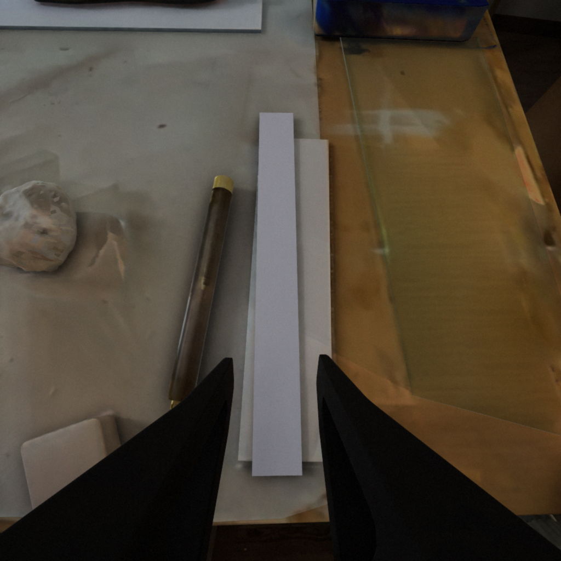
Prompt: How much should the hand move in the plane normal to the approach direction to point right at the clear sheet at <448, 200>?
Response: You'd move 11.0 cm right and 3.8 cm up.

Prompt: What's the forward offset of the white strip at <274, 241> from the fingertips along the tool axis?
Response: Approximately 8.6 cm.

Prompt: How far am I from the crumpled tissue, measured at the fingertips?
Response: approx 14.8 cm

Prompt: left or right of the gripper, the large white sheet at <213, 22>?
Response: The answer is left.

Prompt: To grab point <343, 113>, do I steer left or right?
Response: Should be right.

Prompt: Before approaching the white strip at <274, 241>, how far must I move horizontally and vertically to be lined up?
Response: You'd go 0.2 cm left and 1.9 cm up.

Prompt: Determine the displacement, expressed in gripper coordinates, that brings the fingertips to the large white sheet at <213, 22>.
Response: Move the gripper 5.4 cm left, 15.5 cm up and 22.5 cm forward.

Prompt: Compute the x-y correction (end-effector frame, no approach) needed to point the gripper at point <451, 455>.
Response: Shift it 8.7 cm right and 6.5 cm down.

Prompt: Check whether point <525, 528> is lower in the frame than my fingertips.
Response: Yes.

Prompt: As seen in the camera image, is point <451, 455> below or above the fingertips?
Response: In the camera image, point <451, 455> is below the fingertips.

